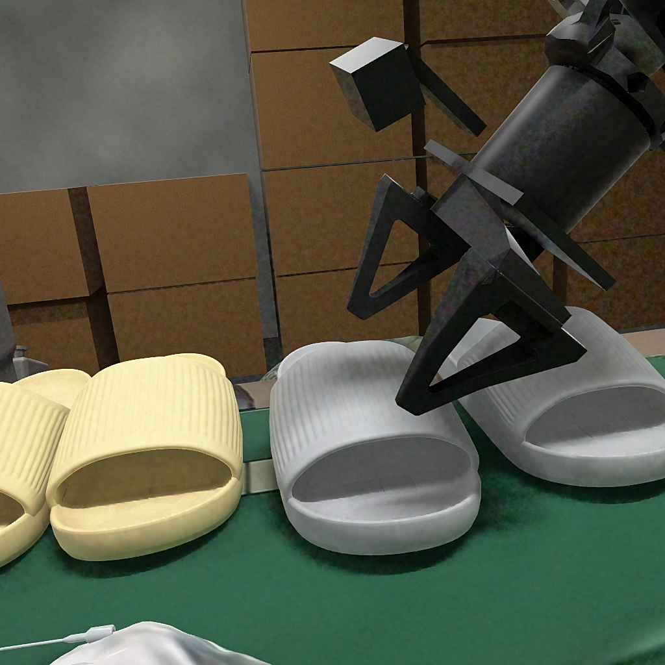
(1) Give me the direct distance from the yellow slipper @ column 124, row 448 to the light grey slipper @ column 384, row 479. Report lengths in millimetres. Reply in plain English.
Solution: The real-world distance between the yellow slipper @ column 124, row 448 and the light grey slipper @ column 384, row 479 is approximately 141mm.
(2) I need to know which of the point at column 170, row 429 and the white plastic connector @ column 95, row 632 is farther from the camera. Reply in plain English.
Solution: Seen from the camera, of the point at column 170, row 429 and the white plastic connector @ column 95, row 632 the further one is the point at column 170, row 429.
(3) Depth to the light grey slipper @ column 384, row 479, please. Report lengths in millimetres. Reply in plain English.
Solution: The distance between the camera and the light grey slipper @ column 384, row 479 comes out to 320mm.
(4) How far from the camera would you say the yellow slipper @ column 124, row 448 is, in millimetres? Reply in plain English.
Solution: The yellow slipper @ column 124, row 448 is at a depth of 302mm.
